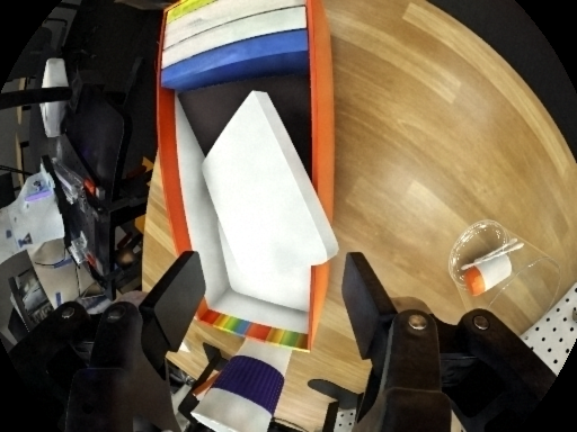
Input: What's the camera depth reading for the clear cup at (512, 289) in mm?
Output: About 124 millimeters.
Input: What's the distance between the surface at (347, 342) and the board book at (267, 181) in mm?
Output: It's about 255 millimeters.
Input: how much further is the surface at (143, 287) than the surface at (500, 135) from the cam
(in mm)
Output: The surface at (143, 287) is farther by 243 millimeters.
Input: Depth of the surface at (424, 28) from the viewer in mm?
Output: The depth is 115 millimeters.
Input: I need to know which is nearer the camera, the board book at (267, 181) or the surface at (347, 342).
Output: The board book at (267, 181), by the look of it.
Input: Distance of the surface at (418, 56) from the lens in mm?
Output: 129 millimeters, roughly.
Input: Depth-wise, how much farther is the surface at (326, 354) than the surface at (423, 331) in mm?
Output: That's about 235 millimeters.
Input: Please estimate how far the clear cup at (512, 289) lies from the surface at (326, 354). (in mm)
Output: That's roughly 262 millimeters.
